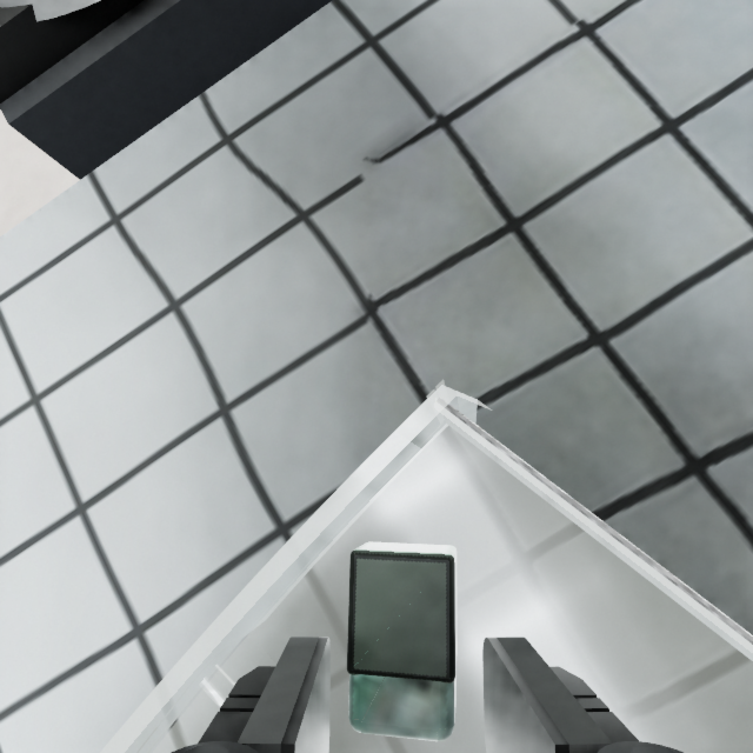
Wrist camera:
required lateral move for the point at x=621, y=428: right
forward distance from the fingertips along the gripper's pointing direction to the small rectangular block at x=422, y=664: 0.5 centimeters
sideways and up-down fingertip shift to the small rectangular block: right by 0.3 centimeters, then up by 0.6 centimeters
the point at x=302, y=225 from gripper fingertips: 12.4 centimeters
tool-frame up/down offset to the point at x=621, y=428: up by 4.8 centimeters
